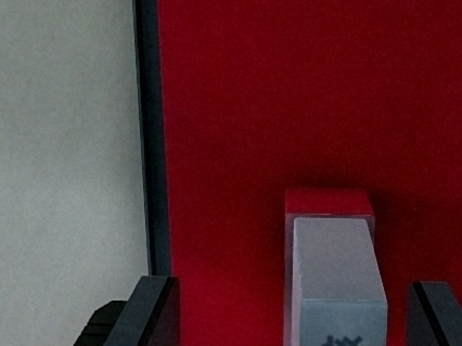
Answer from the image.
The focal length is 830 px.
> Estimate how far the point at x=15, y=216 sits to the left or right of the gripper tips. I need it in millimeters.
67 mm to the left
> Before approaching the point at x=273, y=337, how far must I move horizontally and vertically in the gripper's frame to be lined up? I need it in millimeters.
4 mm to the left, 18 mm down
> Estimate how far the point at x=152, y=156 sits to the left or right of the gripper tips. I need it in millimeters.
33 mm to the left
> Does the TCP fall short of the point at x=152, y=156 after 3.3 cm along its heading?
Yes
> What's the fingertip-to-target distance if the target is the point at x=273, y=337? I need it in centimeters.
~4 cm
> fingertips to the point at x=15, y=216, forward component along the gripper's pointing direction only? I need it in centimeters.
~5 cm
